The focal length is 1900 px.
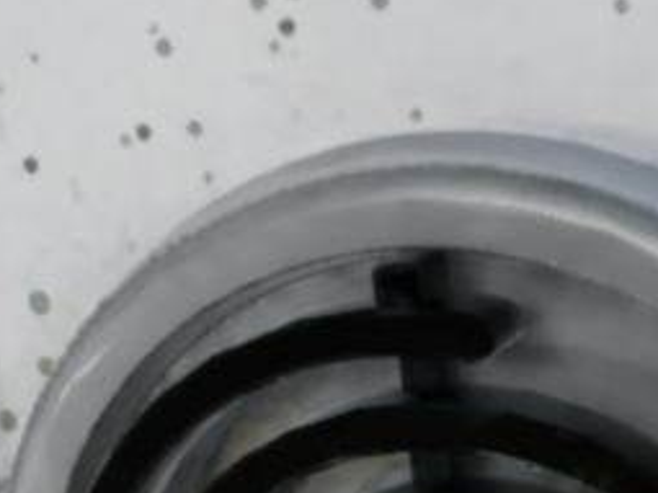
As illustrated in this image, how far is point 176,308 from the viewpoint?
22.8cm

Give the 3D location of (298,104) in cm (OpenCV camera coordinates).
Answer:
(-0.4, -1.7, 22.9)

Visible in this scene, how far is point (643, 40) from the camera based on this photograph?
20.9cm

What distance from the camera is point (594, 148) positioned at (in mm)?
214

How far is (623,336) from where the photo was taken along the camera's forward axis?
21.3cm

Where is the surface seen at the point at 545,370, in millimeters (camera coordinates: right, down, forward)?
(25, 14, 218)

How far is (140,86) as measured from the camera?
0.238m

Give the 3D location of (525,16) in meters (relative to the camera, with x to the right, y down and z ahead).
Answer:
(0.022, -0.026, 0.214)

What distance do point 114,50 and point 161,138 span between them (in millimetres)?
12

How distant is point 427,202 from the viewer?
0.694 ft

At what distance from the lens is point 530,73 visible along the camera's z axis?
0.215m

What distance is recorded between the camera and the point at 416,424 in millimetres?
211

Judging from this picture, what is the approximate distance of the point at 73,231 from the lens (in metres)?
0.247
